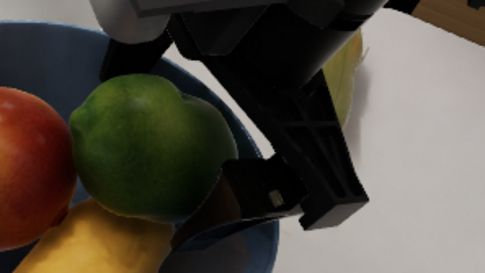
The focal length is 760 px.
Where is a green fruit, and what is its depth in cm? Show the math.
Position in the image: (142, 141)
Opposite edges: (99, 205), (186, 94)
Apparent span = √((186 - 99)² + (205 - 94)²) = 141 px
Actual span ≈ 6.7 cm
Distance from the camera = focal length · actual span / apparent span = 760 · 6.7 / 141 = 36.1 cm
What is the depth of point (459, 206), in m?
0.54
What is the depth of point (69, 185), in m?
0.36
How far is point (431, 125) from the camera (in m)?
0.59
